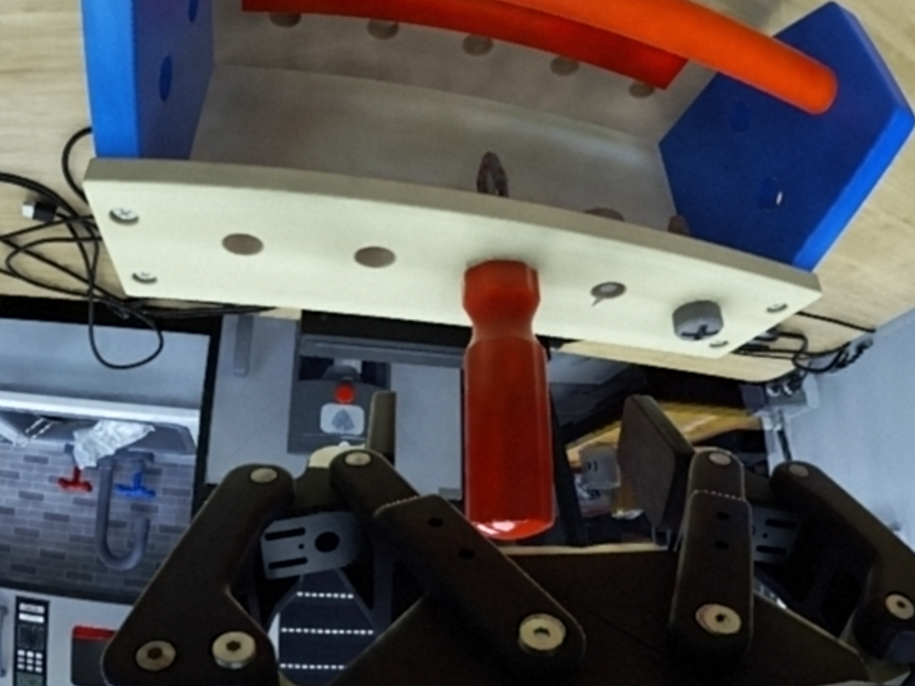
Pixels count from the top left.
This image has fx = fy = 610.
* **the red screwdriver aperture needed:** 24mm
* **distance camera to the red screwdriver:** 175mm
